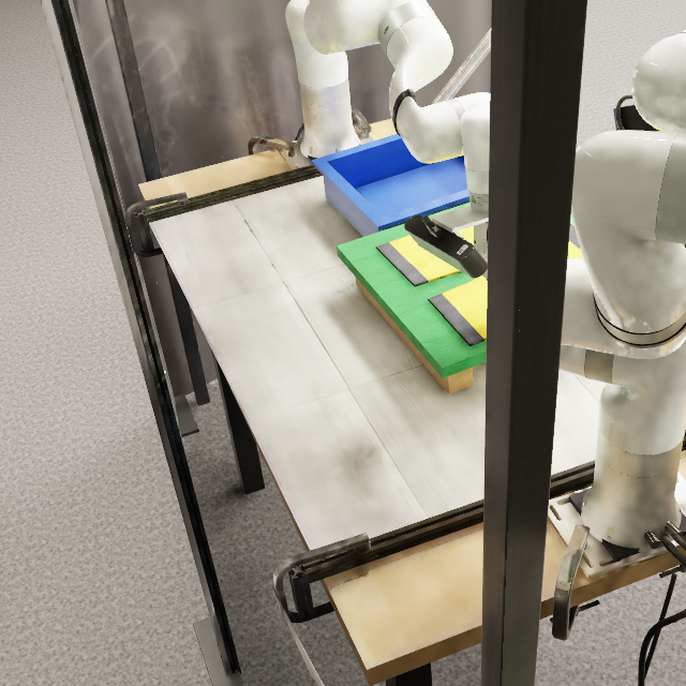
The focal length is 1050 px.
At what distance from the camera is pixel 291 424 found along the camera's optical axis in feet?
4.918

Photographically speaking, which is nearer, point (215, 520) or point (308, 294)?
point (308, 294)

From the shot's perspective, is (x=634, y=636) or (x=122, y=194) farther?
(x=122, y=194)

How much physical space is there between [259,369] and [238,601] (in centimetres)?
84.0

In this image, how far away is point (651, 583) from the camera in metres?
2.196

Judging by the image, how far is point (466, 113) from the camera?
4.465ft

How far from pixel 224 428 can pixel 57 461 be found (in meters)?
0.428

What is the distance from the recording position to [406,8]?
1.504m

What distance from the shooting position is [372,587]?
4.142 feet

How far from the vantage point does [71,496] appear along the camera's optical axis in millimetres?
2553

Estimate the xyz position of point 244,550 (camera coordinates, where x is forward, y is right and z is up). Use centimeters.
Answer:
(236.9, -22.2, -46.8)

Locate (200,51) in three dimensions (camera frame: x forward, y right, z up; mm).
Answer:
(2324, -315, 645)

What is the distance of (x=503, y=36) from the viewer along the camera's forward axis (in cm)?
54.3

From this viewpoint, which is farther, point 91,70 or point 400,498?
point 91,70

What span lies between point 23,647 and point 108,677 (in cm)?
21.7

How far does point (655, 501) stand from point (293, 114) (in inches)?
62.47

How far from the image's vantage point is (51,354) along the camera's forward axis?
3008 millimetres
